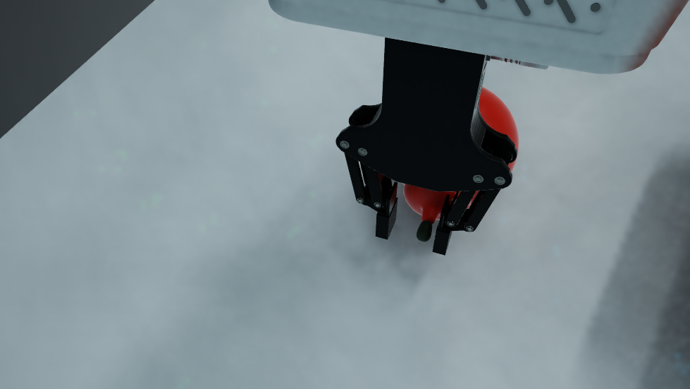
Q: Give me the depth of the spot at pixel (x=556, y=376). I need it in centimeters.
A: 29.1 cm.
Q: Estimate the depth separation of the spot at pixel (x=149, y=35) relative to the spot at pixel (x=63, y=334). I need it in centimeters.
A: 14.8 cm.
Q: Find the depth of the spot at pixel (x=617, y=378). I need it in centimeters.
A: 28.7 cm.
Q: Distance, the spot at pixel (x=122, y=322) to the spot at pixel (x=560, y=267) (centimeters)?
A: 29.7 cm.
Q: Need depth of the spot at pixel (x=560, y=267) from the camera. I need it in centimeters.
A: 32.4 cm.
